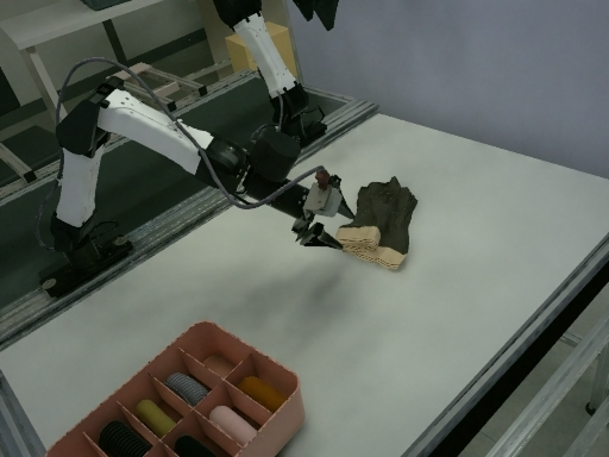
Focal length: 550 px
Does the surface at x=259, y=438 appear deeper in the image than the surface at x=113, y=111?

No

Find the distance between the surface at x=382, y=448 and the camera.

759 mm

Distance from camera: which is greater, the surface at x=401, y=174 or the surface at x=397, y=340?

The surface at x=401, y=174

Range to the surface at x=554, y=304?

919 mm

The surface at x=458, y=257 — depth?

1029 mm

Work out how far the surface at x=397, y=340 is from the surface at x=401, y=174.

498 mm

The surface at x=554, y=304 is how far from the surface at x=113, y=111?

792 mm

